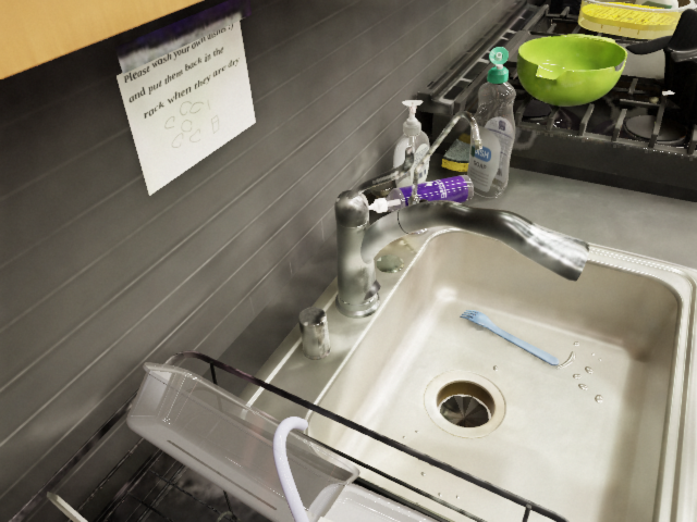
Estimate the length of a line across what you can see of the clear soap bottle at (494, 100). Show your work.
True size ≈ 25.0 cm
Opposite edges: (487, 197), (499, 46)
Size in the image = √((499 - 487)² + (197 - 46)²) = 151 px
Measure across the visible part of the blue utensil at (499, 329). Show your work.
True size ≈ 16.8 cm
Opposite edges: (465, 312), (558, 361)
Size in the image = √((558 - 465)² + (361 - 312)²) = 105 px
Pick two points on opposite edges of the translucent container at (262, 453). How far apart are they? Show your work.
True size ≈ 18.9 cm
Opposite edges: (143, 377), (335, 500)
Size in the image = √((335 - 143)² + (500 - 377)²) = 228 px
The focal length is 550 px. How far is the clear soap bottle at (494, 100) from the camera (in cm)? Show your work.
Distance from the camera = focal length · true size / size in the image = 550 · 25.0 / 151 = 91.1 cm
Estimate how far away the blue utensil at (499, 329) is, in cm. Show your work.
Distance from the camera = focal length · true size / size in the image = 550 · 16.8 / 105 = 88.0 cm
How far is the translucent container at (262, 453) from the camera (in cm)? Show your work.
Distance from the camera = focal length · true size / size in the image = 550 · 18.9 / 228 = 45.6 cm
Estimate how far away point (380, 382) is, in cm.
82.1
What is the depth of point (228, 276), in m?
0.70
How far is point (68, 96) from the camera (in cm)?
44.1
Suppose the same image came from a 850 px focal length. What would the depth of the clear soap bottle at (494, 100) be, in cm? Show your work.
Distance from the camera = focal length · true size / size in the image = 850 · 25.0 / 151 = 140.7 cm
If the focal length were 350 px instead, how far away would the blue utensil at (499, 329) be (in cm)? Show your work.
Distance from the camera = focal length · true size / size in the image = 350 · 16.8 / 105 = 56.0 cm
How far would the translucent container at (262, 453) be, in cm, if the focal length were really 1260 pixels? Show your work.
Distance from the camera = focal length · true size / size in the image = 1260 · 18.9 / 228 = 104.4 cm
